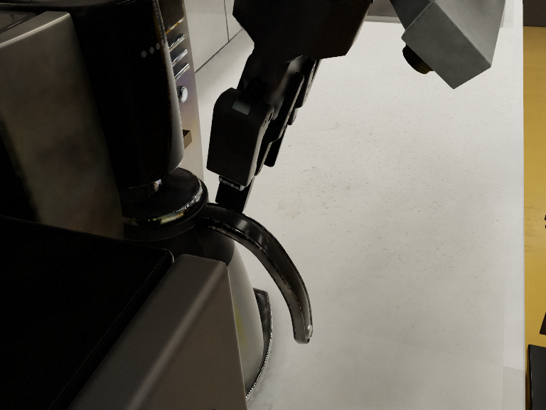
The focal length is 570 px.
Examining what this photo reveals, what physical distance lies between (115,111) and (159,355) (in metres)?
0.238

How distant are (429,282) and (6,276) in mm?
525

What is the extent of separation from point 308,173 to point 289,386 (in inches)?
14.61

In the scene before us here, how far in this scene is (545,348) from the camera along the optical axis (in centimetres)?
150.7

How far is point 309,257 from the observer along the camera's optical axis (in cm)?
68.7

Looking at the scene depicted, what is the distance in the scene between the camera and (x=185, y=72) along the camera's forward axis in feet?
1.588

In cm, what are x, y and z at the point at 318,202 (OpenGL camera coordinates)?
(6.3, 0.3, -77.6)

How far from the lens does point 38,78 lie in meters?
0.316

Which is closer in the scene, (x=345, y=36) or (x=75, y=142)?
(x=345, y=36)

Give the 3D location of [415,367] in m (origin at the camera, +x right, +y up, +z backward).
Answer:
(0.138, -0.158, -0.549)

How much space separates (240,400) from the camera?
0.231m

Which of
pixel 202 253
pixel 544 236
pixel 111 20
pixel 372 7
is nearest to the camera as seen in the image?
pixel 111 20

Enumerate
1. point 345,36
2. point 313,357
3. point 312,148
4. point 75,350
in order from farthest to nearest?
point 312,148
point 313,357
point 345,36
point 75,350

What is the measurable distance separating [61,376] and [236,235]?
0.274 metres

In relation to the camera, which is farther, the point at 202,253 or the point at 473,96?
the point at 473,96

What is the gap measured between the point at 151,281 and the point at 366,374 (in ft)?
1.324

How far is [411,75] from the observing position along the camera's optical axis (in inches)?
43.09

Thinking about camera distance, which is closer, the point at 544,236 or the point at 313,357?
the point at 313,357

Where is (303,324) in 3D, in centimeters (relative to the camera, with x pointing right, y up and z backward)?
(2.5, -9.8, -46.3)

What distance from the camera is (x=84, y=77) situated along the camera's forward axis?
349mm

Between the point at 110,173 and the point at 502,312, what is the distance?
0.433 m

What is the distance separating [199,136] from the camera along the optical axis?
53.5 cm

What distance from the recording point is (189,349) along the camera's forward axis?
0.573 feet
